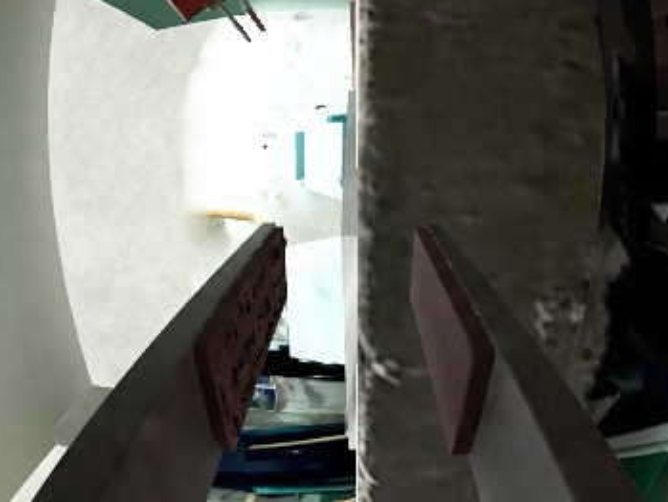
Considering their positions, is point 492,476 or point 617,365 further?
point 617,365

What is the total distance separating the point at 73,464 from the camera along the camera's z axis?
0.082ft

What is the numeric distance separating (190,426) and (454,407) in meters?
0.035

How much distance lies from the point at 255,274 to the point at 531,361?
0.048 m

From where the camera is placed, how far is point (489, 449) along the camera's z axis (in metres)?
0.041

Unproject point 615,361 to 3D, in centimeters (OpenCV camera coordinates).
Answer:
(27.1, 10.1, 29.3)

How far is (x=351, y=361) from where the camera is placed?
0.414 ft

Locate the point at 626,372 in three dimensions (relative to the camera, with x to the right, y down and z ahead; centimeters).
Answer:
(26.8, 10.6, 27.1)

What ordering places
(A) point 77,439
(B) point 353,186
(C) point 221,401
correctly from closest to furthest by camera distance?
(A) point 77,439, (C) point 221,401, (B) point 353,186

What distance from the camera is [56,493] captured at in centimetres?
2.2

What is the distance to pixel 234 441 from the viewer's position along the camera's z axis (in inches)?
2.04

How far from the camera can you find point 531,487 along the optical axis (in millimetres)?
28

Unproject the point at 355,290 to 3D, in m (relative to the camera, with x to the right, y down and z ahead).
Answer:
(0.006, 0.011, 0.104)

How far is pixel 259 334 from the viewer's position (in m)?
0.070

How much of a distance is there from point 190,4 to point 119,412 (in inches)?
26.93

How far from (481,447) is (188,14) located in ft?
2.276

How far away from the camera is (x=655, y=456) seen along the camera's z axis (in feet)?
0.707

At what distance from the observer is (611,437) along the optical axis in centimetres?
28.6

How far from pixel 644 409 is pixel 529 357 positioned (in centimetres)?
33.2

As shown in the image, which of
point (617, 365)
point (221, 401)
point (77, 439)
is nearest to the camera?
point (77, 439)

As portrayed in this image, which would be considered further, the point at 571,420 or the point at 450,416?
the point at 450,416

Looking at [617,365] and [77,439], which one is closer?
[77,439]
